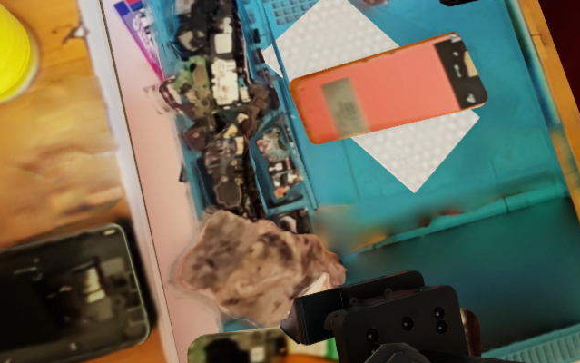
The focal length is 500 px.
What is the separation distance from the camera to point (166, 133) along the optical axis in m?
0.43

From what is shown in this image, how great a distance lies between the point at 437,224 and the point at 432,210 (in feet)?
0.04

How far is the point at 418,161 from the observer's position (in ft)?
1.40

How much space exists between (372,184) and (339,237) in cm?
5.4

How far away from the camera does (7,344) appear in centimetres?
29.8

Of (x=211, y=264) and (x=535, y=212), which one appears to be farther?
(x=535, y=212)

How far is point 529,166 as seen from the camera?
0.43 metres

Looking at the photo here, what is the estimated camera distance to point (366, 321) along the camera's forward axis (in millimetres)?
195

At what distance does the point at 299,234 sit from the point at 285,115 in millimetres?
105

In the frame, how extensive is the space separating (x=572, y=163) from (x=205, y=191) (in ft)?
1.02

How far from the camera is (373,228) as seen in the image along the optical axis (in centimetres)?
41.9

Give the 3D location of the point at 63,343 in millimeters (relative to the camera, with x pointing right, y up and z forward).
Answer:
(-133, -95, 298)

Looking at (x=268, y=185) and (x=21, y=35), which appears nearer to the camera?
(x=21, y=35)

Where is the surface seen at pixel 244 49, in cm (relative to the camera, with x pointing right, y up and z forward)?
(-3.9, 11.5, 43.5)

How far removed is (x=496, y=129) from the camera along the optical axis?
1.432ft

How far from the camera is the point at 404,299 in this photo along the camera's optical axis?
207 millimetres

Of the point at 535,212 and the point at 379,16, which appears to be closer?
the point at 535,212
